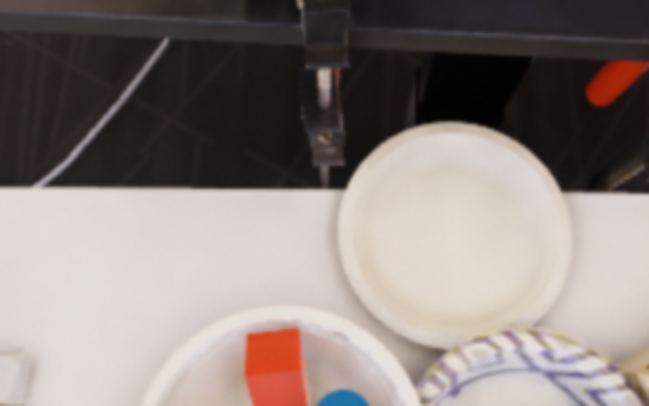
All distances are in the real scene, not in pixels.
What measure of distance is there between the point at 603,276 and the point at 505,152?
0.344 feet

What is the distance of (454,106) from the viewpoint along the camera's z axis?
501 millimetres

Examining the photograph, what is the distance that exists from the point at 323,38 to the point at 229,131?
1.018 m

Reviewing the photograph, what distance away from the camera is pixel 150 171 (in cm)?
120.3

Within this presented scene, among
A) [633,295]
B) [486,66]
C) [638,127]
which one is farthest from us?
[638,127]

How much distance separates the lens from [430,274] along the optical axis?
369mm

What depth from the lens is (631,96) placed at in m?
1.216

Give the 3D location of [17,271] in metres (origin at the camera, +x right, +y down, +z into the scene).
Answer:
(-0.198, 0.045, 0.382)

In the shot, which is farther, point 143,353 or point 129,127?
point 129,127

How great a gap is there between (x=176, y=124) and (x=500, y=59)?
36.13 inches

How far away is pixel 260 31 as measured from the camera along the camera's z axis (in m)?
0.268

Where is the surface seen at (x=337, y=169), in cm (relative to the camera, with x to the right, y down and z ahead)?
(2.9, -6.8, 119.1)

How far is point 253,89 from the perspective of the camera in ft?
4.095

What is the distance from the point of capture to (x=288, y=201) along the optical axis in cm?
38.9

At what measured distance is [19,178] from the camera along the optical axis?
1.208 m

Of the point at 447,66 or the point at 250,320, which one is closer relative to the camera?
the point at 250,320

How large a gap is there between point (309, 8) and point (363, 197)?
0.180 m
